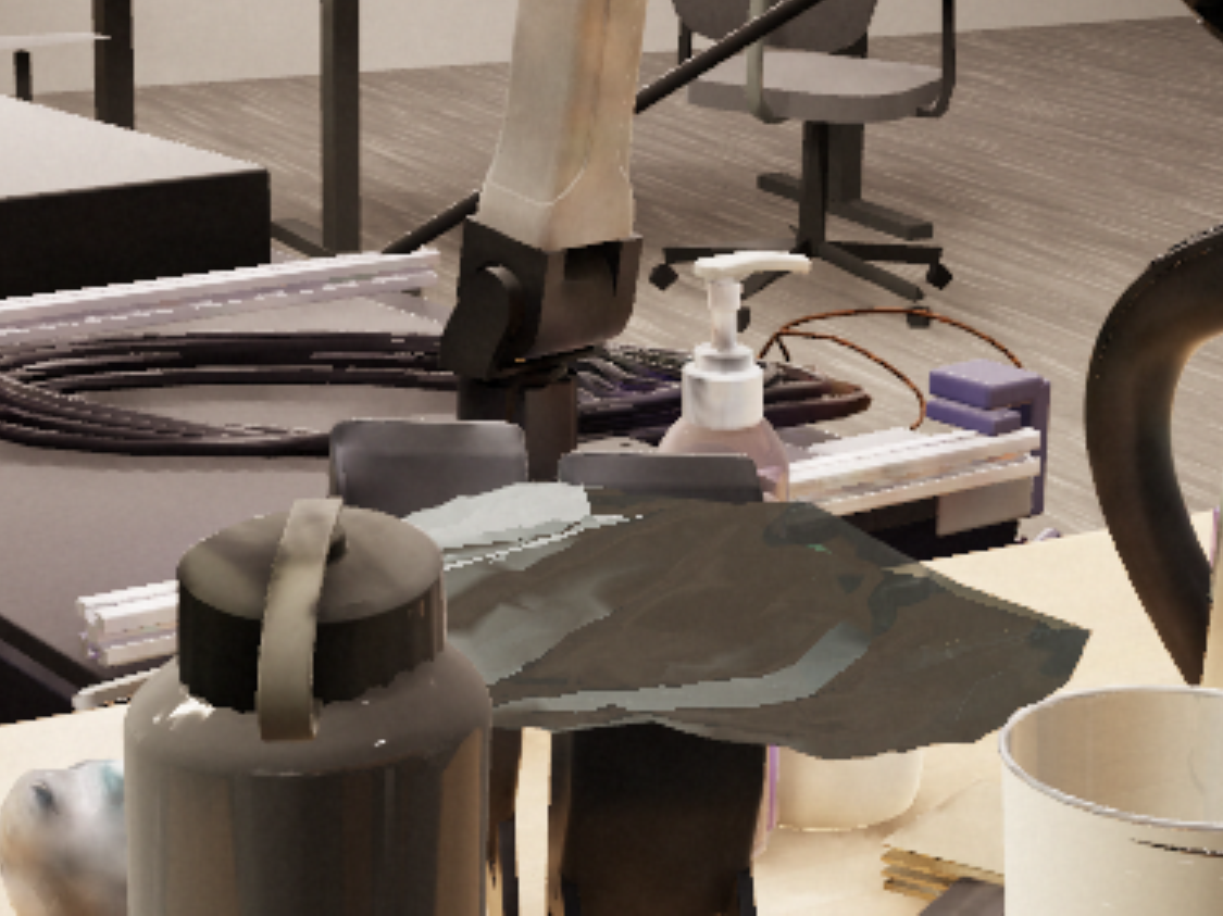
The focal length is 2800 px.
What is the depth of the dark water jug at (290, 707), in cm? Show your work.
True size ≈ 8.2 cm
Edges: (128, 707), (492, 707)
Size in pixels = 492 − 128 = 364 px
Distance from the camera = focal length × true size / size in pixels = 2800 × 8.2 / 364 = 63.1 cm
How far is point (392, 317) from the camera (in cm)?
189.9
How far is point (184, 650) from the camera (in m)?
0.629
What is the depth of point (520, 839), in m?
0.991
